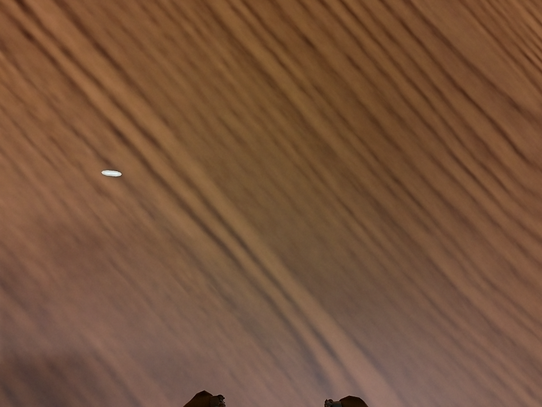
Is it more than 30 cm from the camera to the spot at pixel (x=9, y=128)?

Nope

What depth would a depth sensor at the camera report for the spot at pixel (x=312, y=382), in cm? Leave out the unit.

19.3

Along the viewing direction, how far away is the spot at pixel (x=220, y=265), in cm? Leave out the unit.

19.5

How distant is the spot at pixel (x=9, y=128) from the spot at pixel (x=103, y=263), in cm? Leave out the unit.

4.8

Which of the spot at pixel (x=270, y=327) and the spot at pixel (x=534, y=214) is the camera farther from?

spot at pixel (x=534, y=214)

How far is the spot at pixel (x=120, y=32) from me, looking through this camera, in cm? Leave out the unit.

20.6

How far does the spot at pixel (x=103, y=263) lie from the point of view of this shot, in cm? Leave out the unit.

18.5

